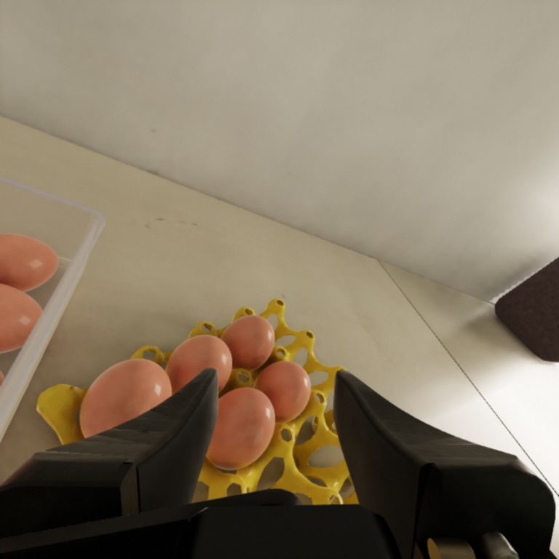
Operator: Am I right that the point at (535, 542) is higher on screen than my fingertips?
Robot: nope
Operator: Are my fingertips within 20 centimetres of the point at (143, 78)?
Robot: nope
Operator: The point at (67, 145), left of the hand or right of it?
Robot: left
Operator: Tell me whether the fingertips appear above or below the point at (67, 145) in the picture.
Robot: below
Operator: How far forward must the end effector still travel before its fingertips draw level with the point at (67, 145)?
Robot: 28.5 centimetres
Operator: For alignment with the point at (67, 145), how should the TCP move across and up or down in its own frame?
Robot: 27.9 centimetres to the left; 18.3 centimetres up
